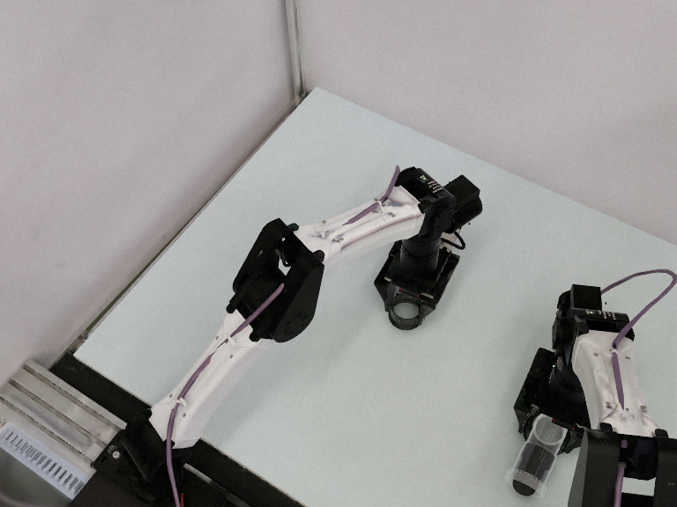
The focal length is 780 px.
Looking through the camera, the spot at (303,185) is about 1.42 metres away.
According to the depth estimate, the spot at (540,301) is 1.27 metres from the camera.
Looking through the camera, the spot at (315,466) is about 1.13 metres away.
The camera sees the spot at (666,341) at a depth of 1.22 metres.
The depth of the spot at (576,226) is 1.35 metres.
